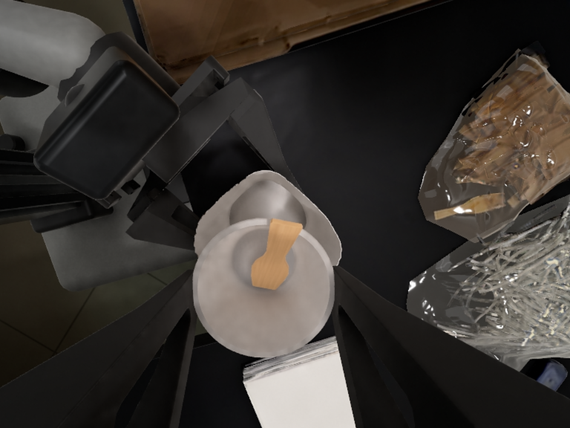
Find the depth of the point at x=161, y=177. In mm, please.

160 mm.

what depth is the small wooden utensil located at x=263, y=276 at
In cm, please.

13.7 cm.

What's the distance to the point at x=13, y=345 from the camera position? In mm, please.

858 mm.

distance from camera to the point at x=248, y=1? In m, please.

0.226 m.

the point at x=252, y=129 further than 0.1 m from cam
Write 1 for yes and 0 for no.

1

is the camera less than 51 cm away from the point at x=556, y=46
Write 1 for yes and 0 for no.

1

